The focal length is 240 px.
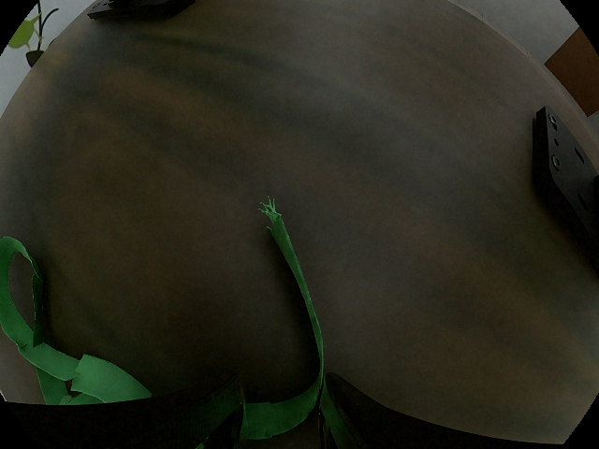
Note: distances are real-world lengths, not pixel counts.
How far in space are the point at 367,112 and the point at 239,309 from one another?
93mm

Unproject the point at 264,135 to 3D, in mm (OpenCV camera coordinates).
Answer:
(-14, -35, 89)

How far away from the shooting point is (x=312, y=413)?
69 millimetres

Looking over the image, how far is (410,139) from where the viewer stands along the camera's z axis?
0.088m

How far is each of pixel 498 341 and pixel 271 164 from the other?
128 mm

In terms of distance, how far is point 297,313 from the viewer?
0.251ft

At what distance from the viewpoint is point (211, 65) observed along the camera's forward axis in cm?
9.7

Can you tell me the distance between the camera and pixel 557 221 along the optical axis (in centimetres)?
8.1

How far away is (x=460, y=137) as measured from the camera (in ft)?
0.291

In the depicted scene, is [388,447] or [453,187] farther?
[453,187]

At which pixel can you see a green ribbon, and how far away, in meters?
(92, 382), 0.059 meters

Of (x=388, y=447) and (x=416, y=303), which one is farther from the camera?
(x=416, y=303)

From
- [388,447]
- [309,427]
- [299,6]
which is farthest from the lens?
[299,6]

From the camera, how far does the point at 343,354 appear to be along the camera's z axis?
0.074 meters

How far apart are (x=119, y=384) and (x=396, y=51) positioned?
213 mm

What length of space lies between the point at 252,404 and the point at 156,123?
0.128 meters

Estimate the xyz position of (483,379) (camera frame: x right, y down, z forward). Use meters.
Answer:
(0.084, 0.071, 0.068)

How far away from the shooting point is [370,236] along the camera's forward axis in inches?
3.19
